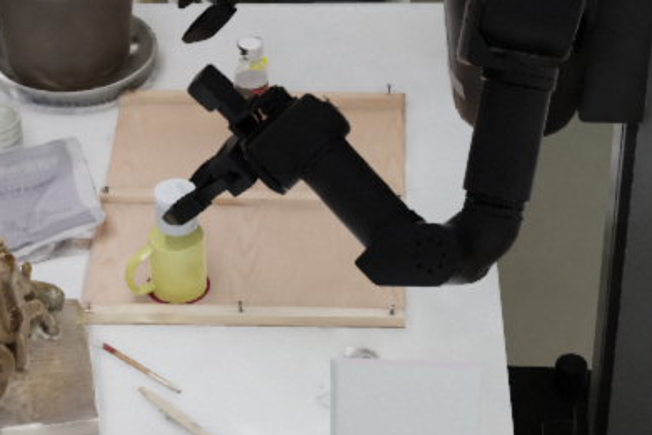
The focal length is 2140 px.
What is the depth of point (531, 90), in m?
2.567
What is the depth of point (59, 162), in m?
3.257
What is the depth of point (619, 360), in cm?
312.5
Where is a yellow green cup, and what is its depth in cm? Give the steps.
Location: (184, 265)
Endpoints: (128, 261), (204, 264)
Apparent size = √((204 - 128)² + (264 - 261)²) = 76 px
Real size ≈ 10.7 cm
Distance from the camera = focal length × real size / apparent size = 2140 × 10.7 / 76 = 301.3 cm
